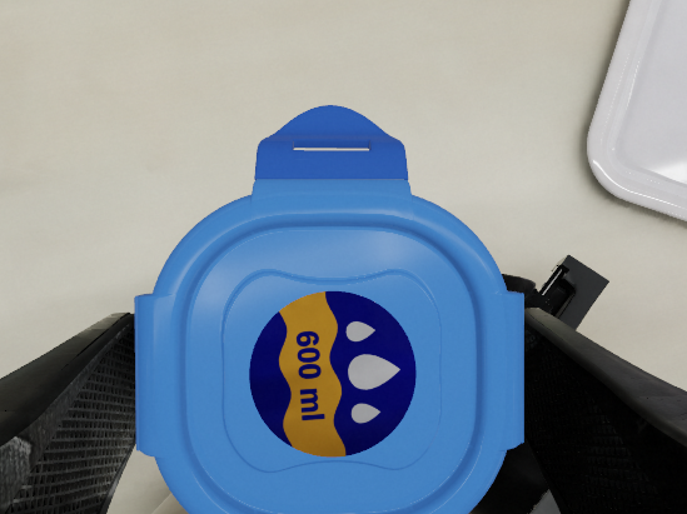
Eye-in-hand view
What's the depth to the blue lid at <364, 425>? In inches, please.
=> 4.2
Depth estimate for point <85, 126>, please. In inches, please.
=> 10.9
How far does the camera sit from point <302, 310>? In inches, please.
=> 4.2
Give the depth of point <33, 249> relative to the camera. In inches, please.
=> 10.8
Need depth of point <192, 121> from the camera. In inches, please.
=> 11.0
